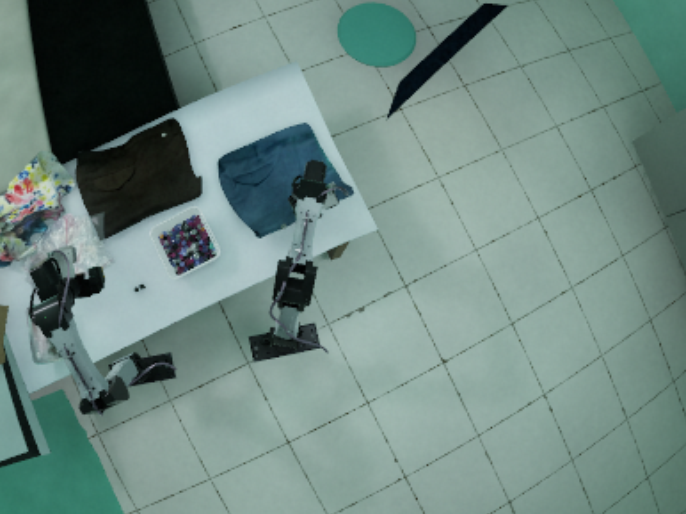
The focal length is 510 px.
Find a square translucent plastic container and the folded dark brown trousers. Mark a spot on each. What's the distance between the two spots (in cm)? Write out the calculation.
Square translucent plastic container: at (191, 212), depth ≈ 153.0 cm
Folded dark brown trousers: at (130, 184), depth ≈ 154.6 cm
Gap across the image ≈ 24.1 cm
Depth gap = 154.6 - 153.0 = 1.6 cm
Total distance = √(gap across the image² + depth gap²) = √(24.1² + 1.6²) = 24.2 cm
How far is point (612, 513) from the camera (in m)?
1.921
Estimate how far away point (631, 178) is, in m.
2.157
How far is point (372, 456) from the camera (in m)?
1.849
